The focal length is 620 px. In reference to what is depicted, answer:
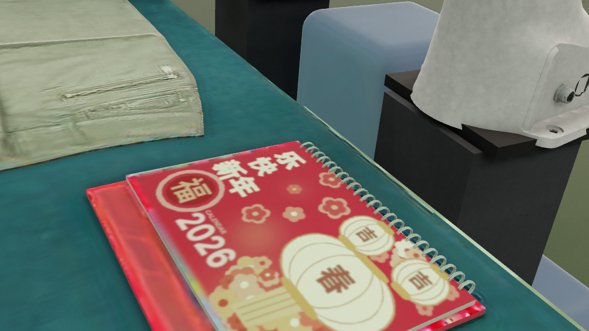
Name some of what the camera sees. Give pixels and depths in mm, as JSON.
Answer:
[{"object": "red desk calendar", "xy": [188, 225], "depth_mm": 398}]

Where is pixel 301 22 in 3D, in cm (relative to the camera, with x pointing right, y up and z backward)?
(1.1, 22.7, -97.3)

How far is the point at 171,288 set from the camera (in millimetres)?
351

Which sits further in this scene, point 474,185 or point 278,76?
point 278,76

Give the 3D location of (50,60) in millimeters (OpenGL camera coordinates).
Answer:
(-250, 108, -633)

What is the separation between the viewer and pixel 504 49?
1.721 feet

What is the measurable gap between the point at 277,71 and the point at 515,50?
52.5cm

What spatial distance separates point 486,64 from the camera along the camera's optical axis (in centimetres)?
53.5

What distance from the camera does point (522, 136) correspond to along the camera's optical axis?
54.3cm

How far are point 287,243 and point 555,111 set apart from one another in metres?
0.319

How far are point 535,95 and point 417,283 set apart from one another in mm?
250

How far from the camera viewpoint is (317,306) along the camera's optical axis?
34.1 centimetres

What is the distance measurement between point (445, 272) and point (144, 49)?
442mm

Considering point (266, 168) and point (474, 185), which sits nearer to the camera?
point (266, 168)

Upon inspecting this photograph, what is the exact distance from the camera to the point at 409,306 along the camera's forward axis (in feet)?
1.137

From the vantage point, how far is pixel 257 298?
34.3 cm

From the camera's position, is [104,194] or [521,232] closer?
[104,194]

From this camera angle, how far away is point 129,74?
2.020 feet
